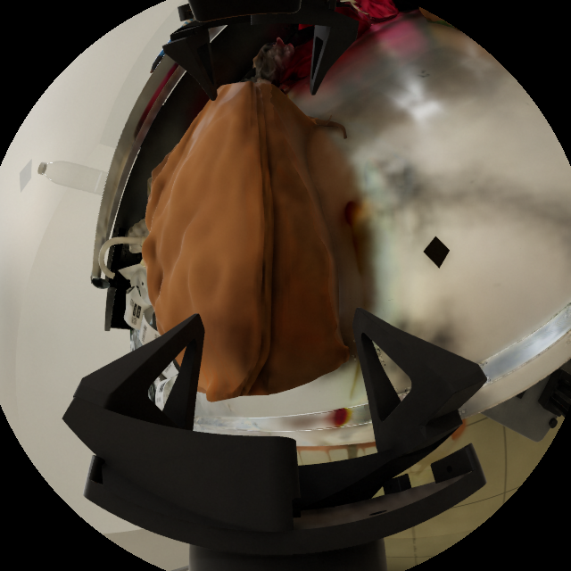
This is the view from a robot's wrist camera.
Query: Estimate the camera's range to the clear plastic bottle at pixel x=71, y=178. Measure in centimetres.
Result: 26.1 cm
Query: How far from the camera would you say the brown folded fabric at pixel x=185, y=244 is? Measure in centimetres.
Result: 15.2 cm
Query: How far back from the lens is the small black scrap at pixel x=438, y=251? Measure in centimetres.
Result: 13.0 cm
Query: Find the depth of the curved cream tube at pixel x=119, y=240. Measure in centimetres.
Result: 41.9 cm
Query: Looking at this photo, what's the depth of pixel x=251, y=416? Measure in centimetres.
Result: 23.8 cm
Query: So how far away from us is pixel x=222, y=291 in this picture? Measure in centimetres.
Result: 12.0 cm
